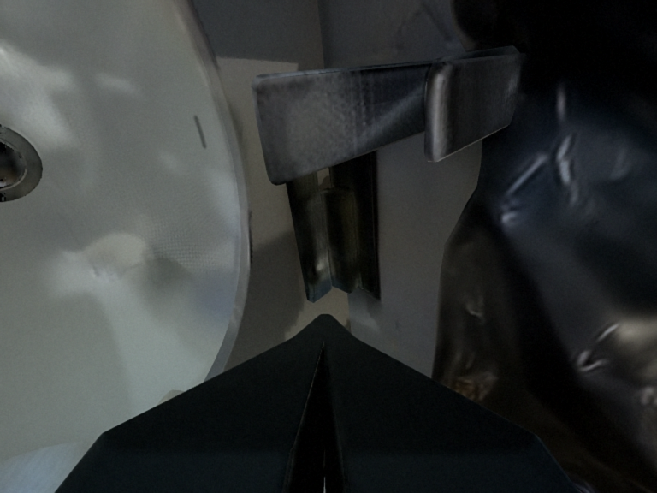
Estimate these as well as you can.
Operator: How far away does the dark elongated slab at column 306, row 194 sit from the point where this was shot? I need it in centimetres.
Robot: 25.5 cm, roughly.
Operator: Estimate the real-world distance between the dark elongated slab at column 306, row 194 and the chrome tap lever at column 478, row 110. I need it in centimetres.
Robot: Around 16.2 cm, point to point.
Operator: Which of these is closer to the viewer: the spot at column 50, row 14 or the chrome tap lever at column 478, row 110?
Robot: The chrome tap lever at column 478, row 110 is closer to the camera.
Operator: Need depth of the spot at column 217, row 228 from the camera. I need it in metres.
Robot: 0.262 m, roughly.
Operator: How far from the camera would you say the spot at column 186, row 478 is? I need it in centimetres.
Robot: Around 2.4 cm.
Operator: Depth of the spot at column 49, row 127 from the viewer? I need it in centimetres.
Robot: It's roughly 24.3 cm from the lens.
